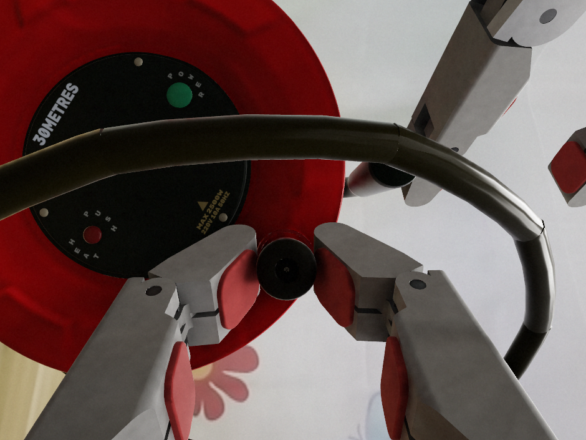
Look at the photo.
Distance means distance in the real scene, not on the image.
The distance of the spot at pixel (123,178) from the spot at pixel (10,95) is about 3.1 inches.
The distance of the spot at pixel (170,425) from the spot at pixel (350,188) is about 9.0 inches.
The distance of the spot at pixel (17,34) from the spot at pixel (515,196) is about 10.0 inches.
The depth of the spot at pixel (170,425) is 4.4 inches.
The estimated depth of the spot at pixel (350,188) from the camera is 12.0 inches.
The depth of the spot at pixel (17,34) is 7.8 inches.
